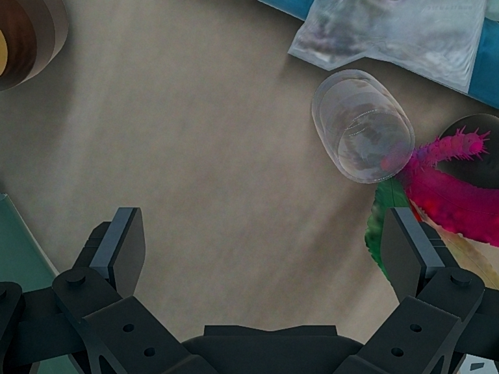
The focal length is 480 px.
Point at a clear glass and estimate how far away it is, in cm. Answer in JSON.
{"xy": [347, 122], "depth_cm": 27.5}
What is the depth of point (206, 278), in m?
0.412
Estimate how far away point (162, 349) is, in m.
0.098
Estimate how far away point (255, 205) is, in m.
0.379
